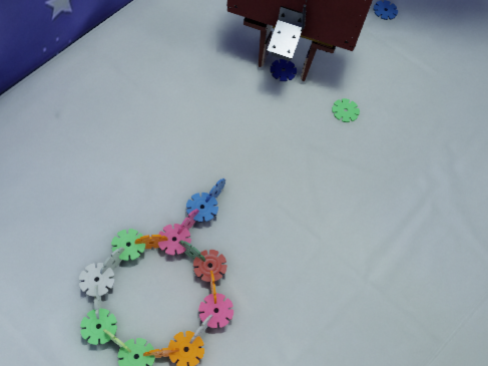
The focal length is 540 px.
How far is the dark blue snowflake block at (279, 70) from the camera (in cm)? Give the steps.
Actual span ≈ 3.3 cm
Edge pixels: (269, 70), (296, 70)
Span in the image = 296 − 269 = 27 px
Depth = focal length × actual span ÷ span in the image = 540 × 3.3 ÷ 27 = 66.0 cm
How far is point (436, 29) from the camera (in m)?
0.709
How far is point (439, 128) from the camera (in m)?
0.639
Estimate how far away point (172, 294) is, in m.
0.527
